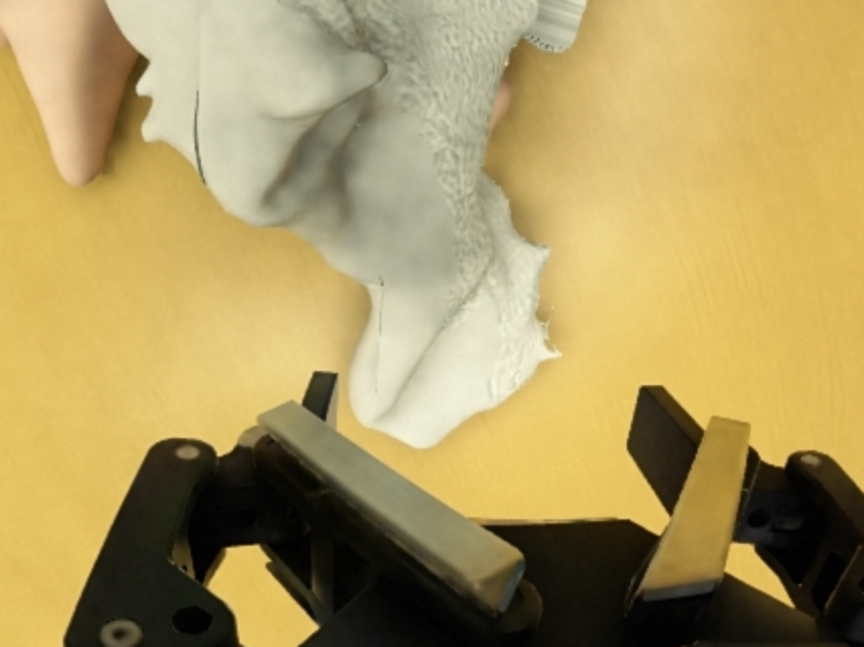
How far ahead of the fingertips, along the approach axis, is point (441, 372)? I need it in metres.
0.074 m forward.
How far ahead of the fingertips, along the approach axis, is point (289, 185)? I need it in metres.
0.005 m forward.
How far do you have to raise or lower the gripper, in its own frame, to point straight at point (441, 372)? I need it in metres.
It's 0.027 m down in the gripper's frame.
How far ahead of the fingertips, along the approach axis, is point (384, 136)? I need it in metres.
0.021 m forward.
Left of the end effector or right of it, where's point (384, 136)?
It's left for point (384, 136).
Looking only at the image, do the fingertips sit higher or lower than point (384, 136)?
The fingertips are lower in the image.
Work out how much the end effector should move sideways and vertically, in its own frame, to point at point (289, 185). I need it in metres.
It's 0.057 m left and 0.060 m up.
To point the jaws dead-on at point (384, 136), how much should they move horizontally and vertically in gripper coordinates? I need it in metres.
Shift 0.031 m left and 0.073 m up.
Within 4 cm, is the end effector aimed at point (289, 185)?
no
